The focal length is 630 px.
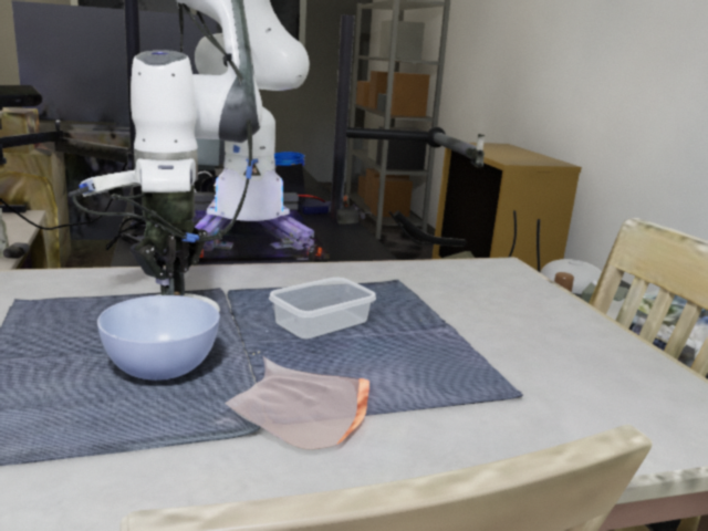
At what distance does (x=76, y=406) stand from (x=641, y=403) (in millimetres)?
708

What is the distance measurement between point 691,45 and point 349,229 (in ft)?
4.245

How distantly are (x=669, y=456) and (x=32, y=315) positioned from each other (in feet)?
2.934

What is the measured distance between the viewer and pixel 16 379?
30.94 inches

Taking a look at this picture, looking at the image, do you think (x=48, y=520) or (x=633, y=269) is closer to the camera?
(x=48, y=520)

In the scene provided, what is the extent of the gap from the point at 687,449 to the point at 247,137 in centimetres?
73.0

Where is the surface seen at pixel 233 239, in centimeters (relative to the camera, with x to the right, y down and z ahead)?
(-27.3, -5.9, 144.6)

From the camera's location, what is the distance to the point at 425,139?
1687 mm

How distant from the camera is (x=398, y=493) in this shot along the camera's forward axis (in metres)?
0.440

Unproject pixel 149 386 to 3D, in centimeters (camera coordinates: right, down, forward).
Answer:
(-25.5, 15.1, 79.2)

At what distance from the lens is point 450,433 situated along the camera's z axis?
74.2 centimetres

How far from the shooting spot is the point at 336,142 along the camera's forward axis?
1663 mm

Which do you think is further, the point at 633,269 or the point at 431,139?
the point at 431,139

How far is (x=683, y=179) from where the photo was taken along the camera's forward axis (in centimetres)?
205.6

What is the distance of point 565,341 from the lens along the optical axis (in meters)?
1.010

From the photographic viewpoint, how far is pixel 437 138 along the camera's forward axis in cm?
164.5

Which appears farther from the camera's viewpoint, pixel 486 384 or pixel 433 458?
pixel 486 384
